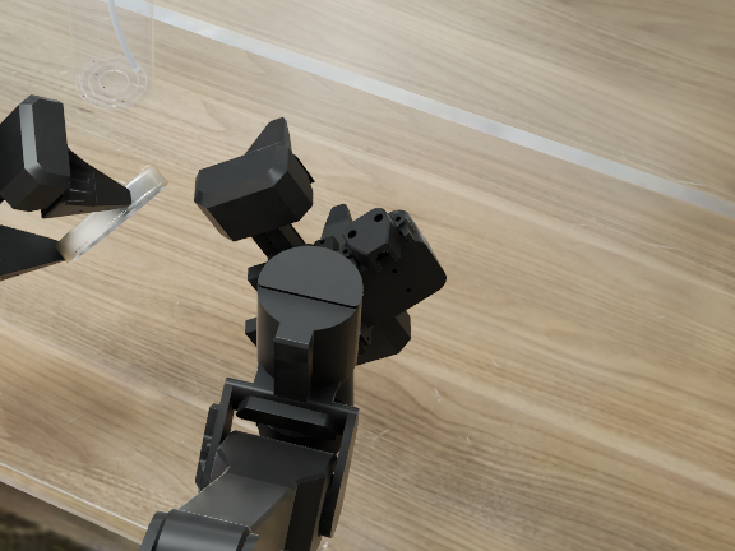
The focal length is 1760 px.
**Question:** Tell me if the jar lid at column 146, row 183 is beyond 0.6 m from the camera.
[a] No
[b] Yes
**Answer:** b

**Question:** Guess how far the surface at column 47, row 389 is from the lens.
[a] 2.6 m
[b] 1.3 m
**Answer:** b

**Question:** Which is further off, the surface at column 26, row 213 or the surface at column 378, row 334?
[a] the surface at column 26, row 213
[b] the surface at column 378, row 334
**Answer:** a

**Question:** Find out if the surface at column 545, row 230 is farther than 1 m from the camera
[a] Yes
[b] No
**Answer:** a

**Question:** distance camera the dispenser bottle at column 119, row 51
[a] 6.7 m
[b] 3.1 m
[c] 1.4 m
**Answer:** c

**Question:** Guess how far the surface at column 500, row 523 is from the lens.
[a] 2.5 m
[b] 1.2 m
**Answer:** b

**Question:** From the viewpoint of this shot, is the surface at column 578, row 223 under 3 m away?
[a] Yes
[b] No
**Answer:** a

